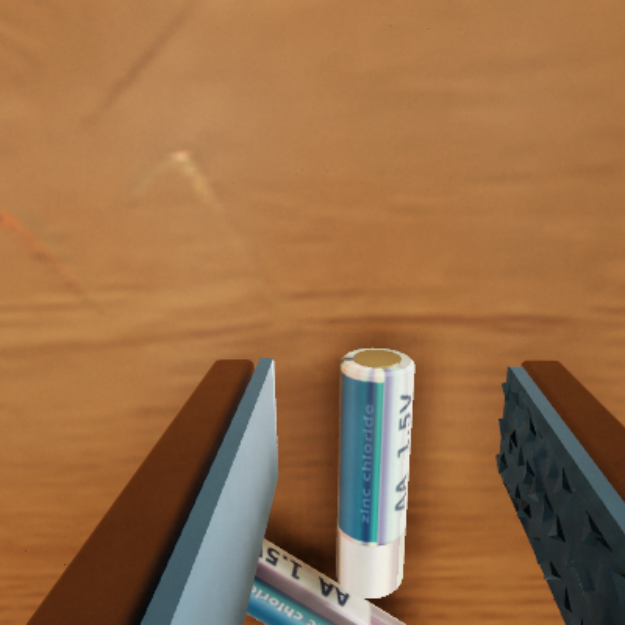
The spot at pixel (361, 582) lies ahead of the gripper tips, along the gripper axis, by 15 mm.
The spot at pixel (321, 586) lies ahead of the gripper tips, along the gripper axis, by 20 mm.
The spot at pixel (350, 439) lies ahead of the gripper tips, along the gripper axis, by 16 mm.
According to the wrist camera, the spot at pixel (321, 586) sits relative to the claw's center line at 49 mm down.
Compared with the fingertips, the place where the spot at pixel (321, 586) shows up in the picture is lower.
